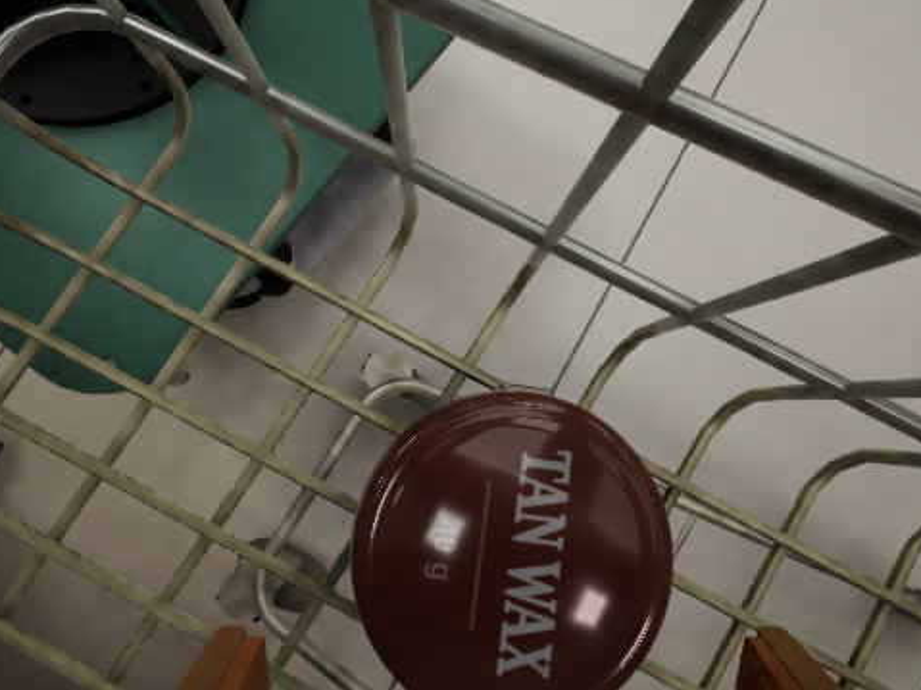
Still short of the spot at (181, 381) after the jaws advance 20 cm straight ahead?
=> yes
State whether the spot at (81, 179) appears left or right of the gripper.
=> left
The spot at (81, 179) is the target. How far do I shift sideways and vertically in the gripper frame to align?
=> left: 27.8 cm; up: 10.4 cm
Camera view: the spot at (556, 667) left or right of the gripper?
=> right
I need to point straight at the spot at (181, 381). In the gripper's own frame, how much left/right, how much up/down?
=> left: 24.0 cm; down: 5.9 cm
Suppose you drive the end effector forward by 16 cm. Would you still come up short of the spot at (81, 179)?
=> yes
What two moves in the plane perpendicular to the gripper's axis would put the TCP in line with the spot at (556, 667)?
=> right: 1.3 cm; down: 1.6 cm
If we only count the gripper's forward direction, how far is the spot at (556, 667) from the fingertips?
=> 1.5 cm
